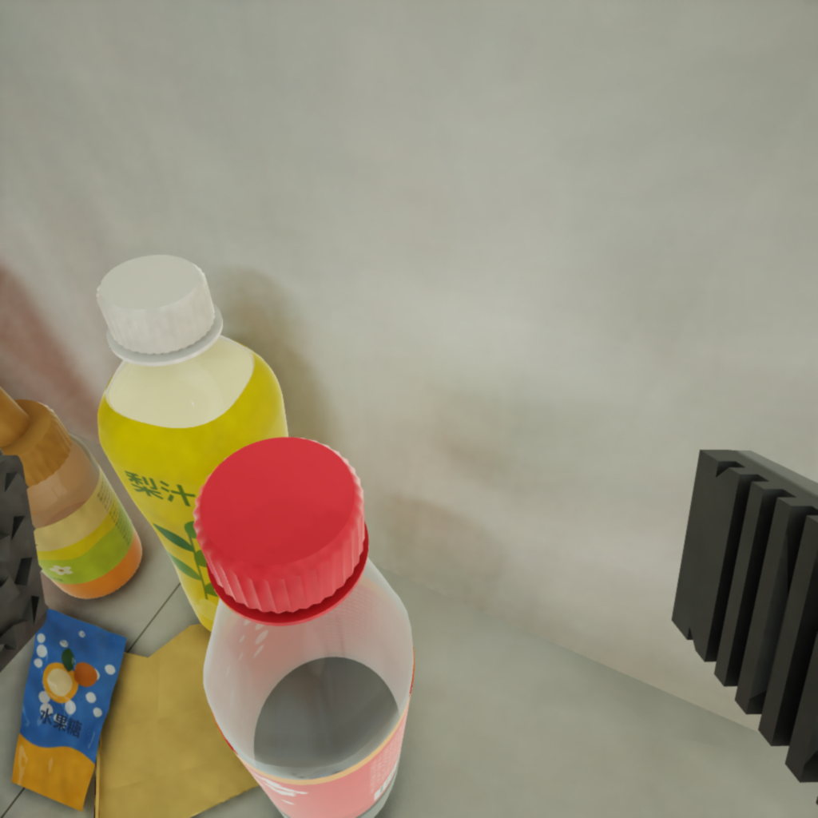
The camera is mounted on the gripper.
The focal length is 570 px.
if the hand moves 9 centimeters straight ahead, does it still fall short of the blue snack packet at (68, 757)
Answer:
yes
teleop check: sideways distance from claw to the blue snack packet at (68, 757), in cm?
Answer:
left 14.4 centimeters
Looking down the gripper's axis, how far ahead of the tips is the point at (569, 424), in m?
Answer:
0.124 meters
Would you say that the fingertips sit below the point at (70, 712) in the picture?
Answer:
no
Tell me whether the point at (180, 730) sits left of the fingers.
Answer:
yes
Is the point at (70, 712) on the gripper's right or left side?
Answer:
left
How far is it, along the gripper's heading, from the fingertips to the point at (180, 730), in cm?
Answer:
16.3 centimeters
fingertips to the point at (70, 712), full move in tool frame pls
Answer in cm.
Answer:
left 14.9 centimeters / down 17.6 centimeters / forward 16.4 centimeters
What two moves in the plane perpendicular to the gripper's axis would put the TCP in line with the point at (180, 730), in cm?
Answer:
left 9.9 centimeters / down 18.7 centimeters
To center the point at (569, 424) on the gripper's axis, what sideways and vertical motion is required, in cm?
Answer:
right 6.6 centimeters / down 2.4 centimeters
